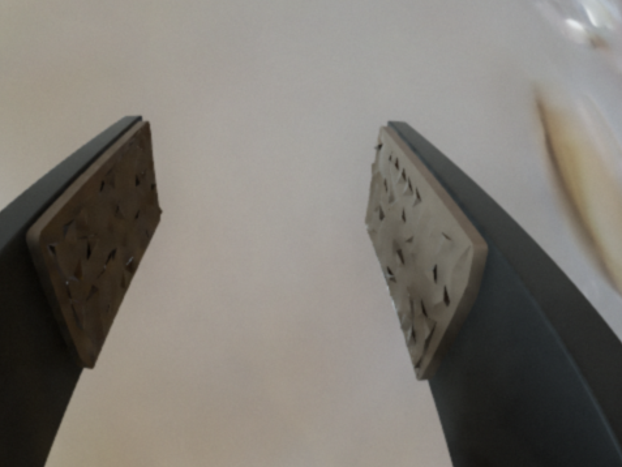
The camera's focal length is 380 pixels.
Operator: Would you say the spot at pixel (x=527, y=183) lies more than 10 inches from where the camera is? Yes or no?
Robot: no
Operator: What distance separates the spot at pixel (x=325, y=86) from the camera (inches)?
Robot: 6.0
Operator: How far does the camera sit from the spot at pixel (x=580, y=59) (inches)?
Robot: 6.9
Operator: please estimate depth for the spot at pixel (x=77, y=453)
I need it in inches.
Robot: 4.5
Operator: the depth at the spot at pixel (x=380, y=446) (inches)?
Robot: 5.0
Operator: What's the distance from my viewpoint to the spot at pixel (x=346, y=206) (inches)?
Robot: 5.6
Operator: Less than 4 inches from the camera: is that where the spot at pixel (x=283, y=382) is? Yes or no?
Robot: no
